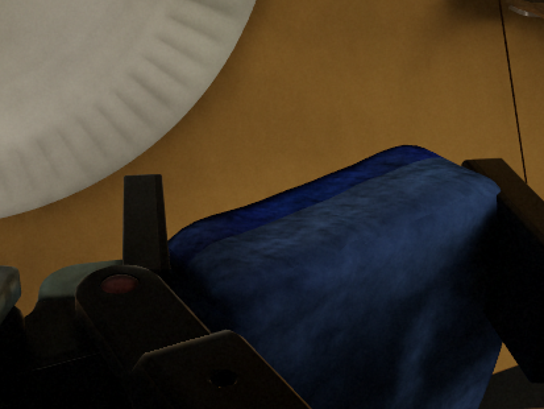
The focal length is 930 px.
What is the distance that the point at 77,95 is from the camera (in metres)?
0.308

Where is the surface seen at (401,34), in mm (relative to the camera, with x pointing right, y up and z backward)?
(45, 60, -339)

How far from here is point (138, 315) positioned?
113mm

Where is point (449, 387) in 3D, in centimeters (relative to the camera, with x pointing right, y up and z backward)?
(3.0, -3.1, -16.6)

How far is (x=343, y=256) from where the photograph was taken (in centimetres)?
13.6

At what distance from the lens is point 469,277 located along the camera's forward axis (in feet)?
0.511

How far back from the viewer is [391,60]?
34.5cm

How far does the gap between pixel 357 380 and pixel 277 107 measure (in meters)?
0.208

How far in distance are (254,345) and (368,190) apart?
0.034 meters

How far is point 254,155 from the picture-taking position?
357 millimetres

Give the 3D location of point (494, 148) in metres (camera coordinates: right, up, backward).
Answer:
(0.088, 0.022, -0.384)

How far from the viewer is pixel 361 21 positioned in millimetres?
331

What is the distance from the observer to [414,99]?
0.359 metres

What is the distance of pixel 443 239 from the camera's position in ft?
0.485
